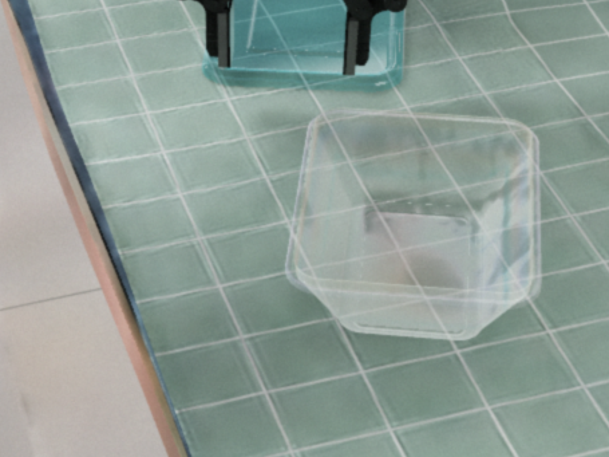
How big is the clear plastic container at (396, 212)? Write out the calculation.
Real span ~ 11.7 cm
Opposite edges: (293, 216), (540, 233)
Span in the image = sqrt((540 - 293)**2 + (233 - 216)**2) = 248 px
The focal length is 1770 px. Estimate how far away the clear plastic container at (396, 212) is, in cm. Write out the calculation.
Distance = focal length * real span / span in the image = 1770 * 11.7 / 248 = 83.5 cm
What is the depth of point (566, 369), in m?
0.833
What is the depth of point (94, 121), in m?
0.997
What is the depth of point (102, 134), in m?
0.986
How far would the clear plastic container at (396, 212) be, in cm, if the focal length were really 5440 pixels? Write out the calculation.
Distance = focal length * real span / span in the image = 5440 * 11.7 / 248 = 256.6 cm
